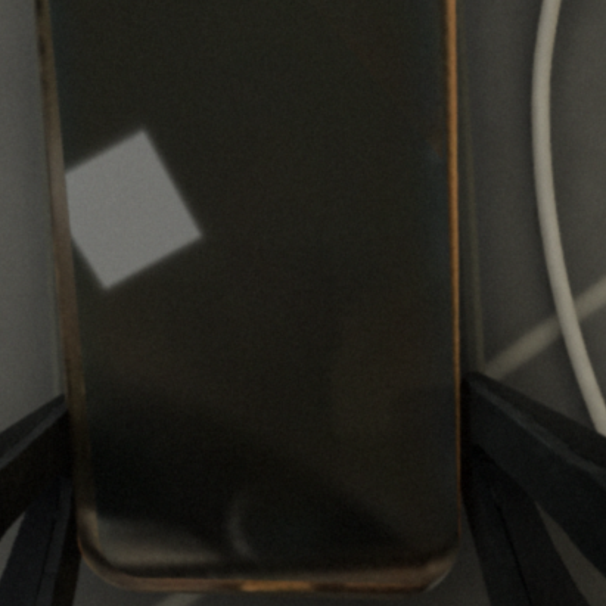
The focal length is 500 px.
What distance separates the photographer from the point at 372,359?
88 millimetres

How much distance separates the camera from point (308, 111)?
87 mm

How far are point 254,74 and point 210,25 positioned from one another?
11 mm

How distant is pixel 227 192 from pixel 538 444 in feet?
0.200

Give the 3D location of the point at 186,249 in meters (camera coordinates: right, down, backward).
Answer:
(-0.020, -0.009, -0.085)

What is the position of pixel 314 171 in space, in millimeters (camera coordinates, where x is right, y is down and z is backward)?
(2, -22, -87)

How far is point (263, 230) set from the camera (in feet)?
0.283

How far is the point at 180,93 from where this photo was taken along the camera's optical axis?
0.085m

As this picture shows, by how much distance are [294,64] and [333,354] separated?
0.050 meters

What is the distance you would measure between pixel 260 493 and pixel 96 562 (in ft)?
0.107

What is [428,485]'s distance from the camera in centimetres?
8.8

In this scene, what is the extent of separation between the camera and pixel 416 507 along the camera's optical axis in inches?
3.47

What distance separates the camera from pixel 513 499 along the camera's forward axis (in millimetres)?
87

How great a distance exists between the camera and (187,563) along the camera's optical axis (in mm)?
84
